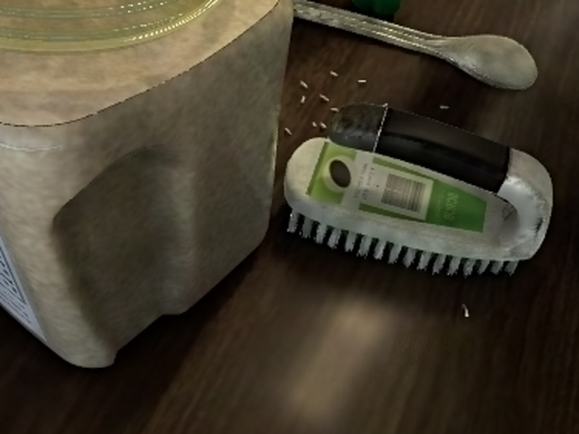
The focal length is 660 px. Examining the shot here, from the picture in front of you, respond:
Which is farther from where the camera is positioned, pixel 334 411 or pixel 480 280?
pixel 480 280

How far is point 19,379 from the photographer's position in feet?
0.78

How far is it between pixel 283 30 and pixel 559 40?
260 millimetres

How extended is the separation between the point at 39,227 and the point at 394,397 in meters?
0.14

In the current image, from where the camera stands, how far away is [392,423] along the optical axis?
239mm

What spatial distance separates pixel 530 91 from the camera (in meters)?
0.35

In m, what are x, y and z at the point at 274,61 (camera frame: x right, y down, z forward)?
(-0.004, -0.044, 0.189)

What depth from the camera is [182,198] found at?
20.0 centimetres

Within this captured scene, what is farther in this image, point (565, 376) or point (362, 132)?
point (565, 376)

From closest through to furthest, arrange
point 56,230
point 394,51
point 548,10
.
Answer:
point 56,230 → point 394,51 → point 548,10

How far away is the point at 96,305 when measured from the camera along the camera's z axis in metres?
0.21

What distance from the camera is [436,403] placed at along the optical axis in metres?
0.24

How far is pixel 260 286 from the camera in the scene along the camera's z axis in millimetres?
267

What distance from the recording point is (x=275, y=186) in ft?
0.97

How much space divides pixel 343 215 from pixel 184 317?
2.80 inches

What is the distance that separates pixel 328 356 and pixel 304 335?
12mm

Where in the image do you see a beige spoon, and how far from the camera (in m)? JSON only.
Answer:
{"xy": [488, 53], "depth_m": 0.346}

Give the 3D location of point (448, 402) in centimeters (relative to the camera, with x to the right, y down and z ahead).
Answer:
(6.0, 7.0, 24.5)
